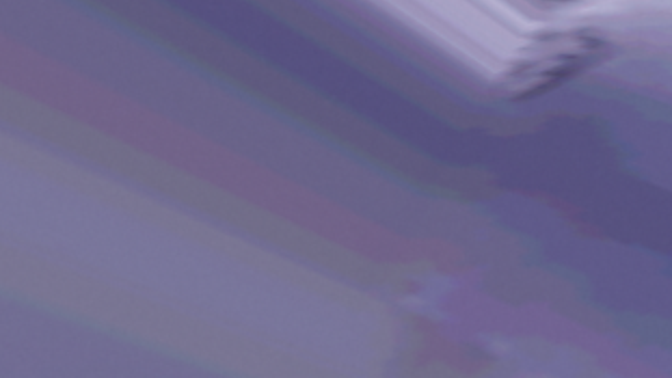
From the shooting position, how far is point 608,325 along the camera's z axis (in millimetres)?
90

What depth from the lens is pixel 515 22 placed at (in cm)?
12.6

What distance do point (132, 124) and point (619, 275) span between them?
0.043 meters

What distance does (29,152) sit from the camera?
78 millimetres

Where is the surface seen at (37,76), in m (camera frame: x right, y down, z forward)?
(-0.023, -0.009, 0.081)

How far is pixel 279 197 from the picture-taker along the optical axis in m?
0.091

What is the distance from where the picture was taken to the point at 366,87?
0.342ft

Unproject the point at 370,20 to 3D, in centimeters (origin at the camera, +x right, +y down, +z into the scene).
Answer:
(0.3, -1.7, 10.9)

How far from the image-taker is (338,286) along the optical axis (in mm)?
91

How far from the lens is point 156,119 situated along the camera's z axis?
8.6 cm

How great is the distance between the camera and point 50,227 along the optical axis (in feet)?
0.245

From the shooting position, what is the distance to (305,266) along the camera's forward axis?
0.295 feet

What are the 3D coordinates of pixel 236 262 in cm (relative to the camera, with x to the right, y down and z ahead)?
(-0.8, 0.6, 8.6)
